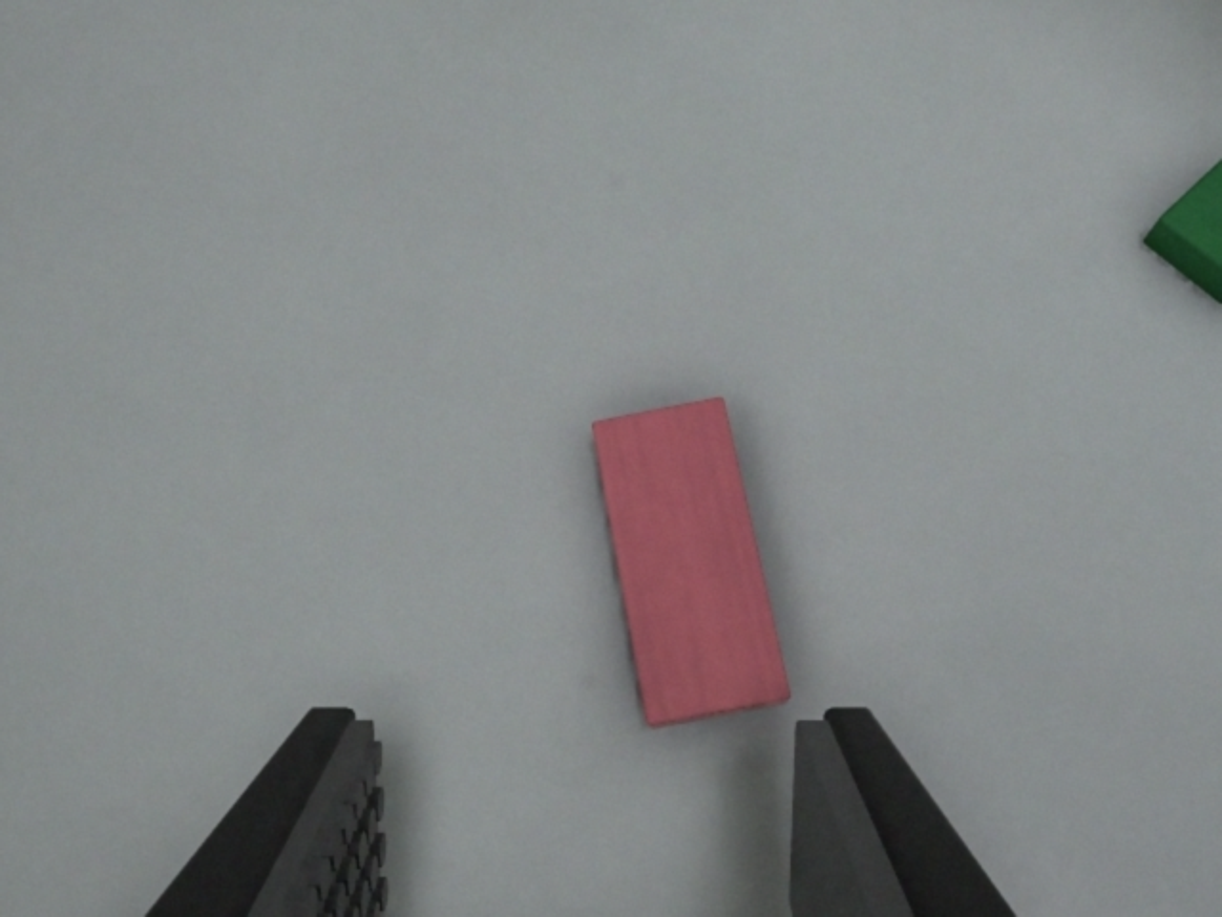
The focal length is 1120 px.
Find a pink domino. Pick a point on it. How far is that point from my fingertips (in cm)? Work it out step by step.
Where the fingertips would meet: pixel (590, 808), depth ≈ 11.1 cm
Pink domino: pixel (644, 469), depth ≈ 15.4 cm
Ahead = object depth − fingertip depth = 15.4 − 11.1 = 4.3 cm
Right of the fingertips ≈ 0.7 cm
Down from the fingertips ≈ -3.3 cm
Straight-line distance = √(ahead² + right² + down²) = √(4.3² + 0.7² + (-3.3)²) = 5.5 cm
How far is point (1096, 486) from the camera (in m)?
0.156
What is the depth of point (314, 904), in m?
0.083
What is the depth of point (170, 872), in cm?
15.0
